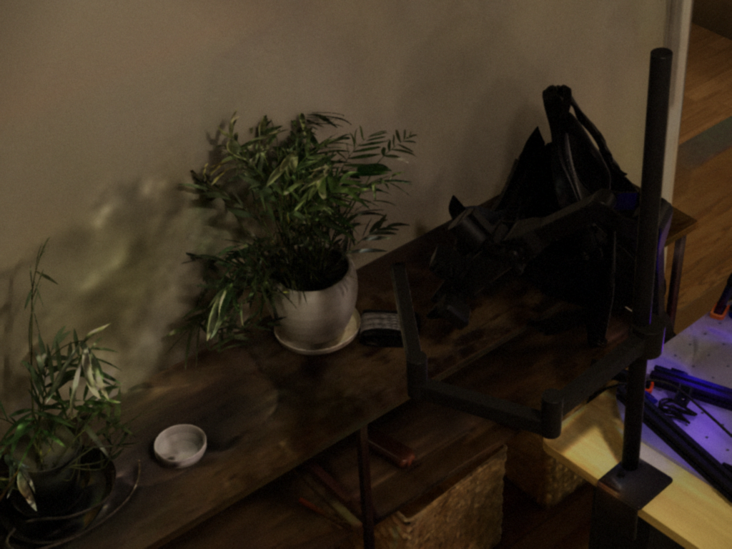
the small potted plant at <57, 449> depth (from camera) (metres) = 2.30
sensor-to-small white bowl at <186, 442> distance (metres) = 2.42
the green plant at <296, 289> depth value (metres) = 2.44
